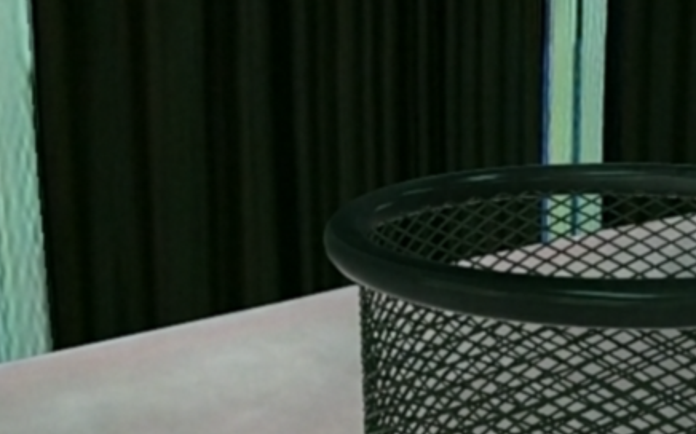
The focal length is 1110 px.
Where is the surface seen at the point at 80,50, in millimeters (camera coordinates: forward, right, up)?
(656, -159, 99)

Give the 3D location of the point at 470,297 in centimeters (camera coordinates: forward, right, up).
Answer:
(14.0, 1.5, -1.0)

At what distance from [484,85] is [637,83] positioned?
0.462ft

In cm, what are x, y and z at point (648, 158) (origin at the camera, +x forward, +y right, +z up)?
(94.1, 25.7, 5.0)

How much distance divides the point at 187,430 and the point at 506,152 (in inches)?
24.29

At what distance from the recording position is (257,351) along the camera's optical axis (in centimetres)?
38.8

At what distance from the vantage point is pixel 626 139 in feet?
3.062

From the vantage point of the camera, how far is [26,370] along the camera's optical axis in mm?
369

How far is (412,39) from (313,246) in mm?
175

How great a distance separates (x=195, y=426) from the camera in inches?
13.18

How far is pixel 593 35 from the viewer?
912 mm

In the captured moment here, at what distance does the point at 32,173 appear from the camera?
0.637m

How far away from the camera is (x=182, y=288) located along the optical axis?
0.722 metres

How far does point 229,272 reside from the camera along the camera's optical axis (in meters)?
0.743

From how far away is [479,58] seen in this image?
2.875 ft
